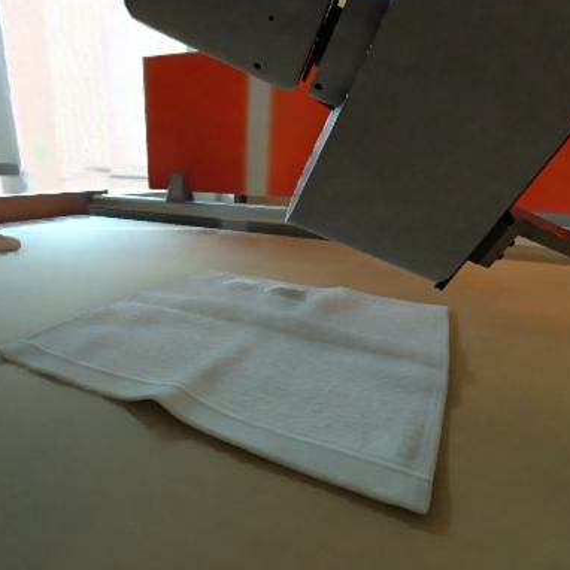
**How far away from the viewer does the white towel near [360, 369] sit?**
Seen from the camera, the white towel near [360, 369] lies at a depth of 29.8 cm.

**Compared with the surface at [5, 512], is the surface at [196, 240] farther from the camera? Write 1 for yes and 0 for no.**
1

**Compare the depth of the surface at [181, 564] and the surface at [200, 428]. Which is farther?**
For the surface at [181, 564] versus the surface at [200, 428], the deeper object is the surface at [200, 428].

